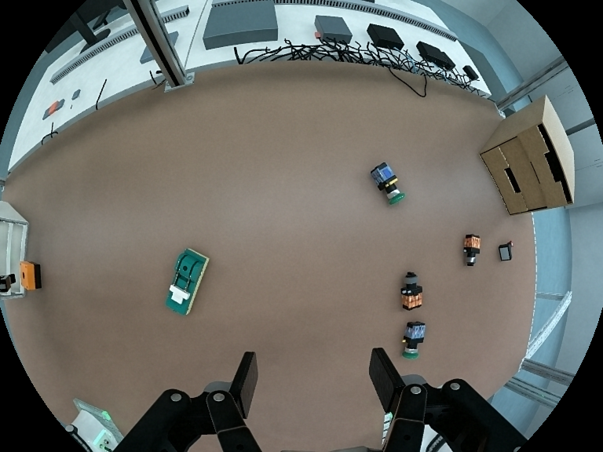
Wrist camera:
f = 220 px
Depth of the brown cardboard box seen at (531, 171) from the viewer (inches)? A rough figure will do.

13 in

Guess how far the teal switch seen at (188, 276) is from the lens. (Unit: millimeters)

331 mm

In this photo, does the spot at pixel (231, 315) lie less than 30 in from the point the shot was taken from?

yes

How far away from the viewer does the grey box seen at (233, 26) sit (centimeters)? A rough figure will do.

40 cm

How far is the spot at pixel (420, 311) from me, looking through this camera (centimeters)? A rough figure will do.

41 cm

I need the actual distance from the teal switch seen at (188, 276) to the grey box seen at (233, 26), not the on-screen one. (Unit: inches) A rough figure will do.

26 in

